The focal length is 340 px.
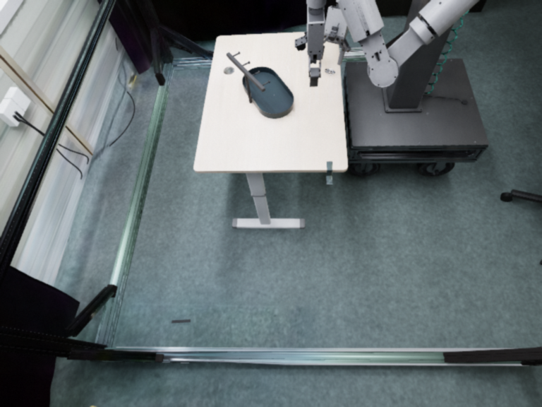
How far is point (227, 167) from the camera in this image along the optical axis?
1.307 m

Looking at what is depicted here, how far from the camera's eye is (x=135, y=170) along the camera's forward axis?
212.1 cm

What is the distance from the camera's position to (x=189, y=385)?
1532mm

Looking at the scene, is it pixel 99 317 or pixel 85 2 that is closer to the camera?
pixel 99 317

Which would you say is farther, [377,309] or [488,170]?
[488,170]

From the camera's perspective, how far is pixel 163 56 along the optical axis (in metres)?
2.418

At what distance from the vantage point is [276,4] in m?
2.396

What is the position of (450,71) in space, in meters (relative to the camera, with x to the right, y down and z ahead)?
(0.928, -0.680, 1.733)

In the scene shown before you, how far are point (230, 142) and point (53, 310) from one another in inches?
44.91

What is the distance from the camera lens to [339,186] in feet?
6.382

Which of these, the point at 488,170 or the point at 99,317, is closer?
the point at 99,317

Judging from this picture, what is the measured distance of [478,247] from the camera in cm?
171.5

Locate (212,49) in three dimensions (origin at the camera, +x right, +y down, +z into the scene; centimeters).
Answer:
(-45.6, -118.7, 259.6)

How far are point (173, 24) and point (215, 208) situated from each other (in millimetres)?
1525

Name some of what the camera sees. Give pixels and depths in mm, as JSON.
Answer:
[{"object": "dark oval tray", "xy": [276, 103], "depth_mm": 1437}]

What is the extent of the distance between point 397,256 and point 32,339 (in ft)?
5.221

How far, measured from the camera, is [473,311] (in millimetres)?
1577

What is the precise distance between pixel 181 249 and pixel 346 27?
1341 mm
